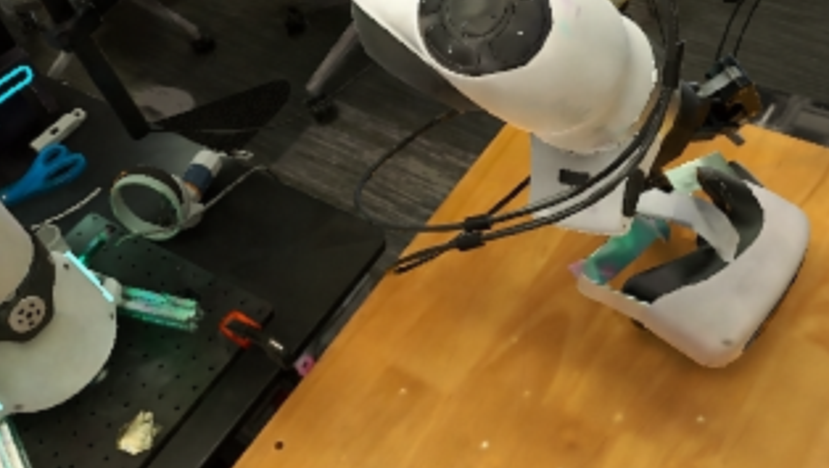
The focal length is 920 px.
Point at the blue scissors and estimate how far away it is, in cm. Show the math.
Location: (40, 170)
Edges: (16, 203), (71, 153)
Apparent size = √((71 - 16)² + (203 - 153)²) = 74 px
Real size ≈ 9.4 cm
Distance from the camera = focal length · real size / apparent size = 920 · 9.4 / 74 = 116.9 cm
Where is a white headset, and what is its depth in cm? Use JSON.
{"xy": [737, 273], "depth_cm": 79.1}
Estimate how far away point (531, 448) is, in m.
0.825
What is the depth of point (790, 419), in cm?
79.0
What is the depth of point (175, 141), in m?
1.203
